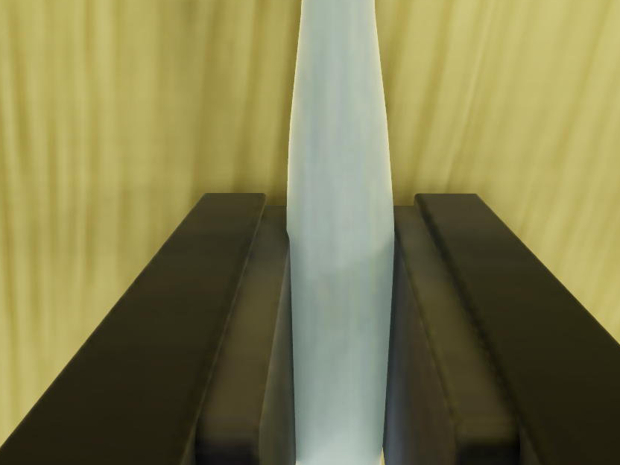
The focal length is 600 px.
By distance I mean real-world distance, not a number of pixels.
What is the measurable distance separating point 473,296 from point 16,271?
2.82 inches

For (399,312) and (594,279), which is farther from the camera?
(594,279)

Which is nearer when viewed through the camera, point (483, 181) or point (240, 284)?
point (240, 284)

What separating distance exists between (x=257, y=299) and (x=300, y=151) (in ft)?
0.04

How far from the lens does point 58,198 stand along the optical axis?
8.3 cm

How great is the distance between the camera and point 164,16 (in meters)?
0.07

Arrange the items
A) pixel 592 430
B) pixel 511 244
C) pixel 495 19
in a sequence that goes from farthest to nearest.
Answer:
pixel 495 19, pixel 511 244, pixel 592 430

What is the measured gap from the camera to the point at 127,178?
0.08 meters

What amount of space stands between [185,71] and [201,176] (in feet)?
0.04

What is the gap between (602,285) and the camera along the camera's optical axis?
0.285 ft

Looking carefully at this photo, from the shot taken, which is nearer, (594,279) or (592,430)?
(592,430)

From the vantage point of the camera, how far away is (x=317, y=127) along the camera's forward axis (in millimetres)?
45

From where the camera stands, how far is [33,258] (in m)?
0.09

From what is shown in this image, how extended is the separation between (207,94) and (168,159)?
0.41 inches

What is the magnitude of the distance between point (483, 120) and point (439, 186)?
0.01 meters

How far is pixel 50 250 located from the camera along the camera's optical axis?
8.6cm

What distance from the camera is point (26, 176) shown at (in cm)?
8.2

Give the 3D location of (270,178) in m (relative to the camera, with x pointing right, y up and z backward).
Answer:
(-0.005, 0.007, -0.082)

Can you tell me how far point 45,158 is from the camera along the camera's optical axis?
0.267 feet

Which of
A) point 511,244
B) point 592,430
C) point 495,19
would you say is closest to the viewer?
point 592,430

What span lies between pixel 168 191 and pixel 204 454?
0.06m

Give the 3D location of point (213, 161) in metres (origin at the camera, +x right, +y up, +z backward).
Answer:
(-0.013, 0.010, -0.081)

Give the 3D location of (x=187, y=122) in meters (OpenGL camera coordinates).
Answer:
(-0.016, 0.014, -0.079)
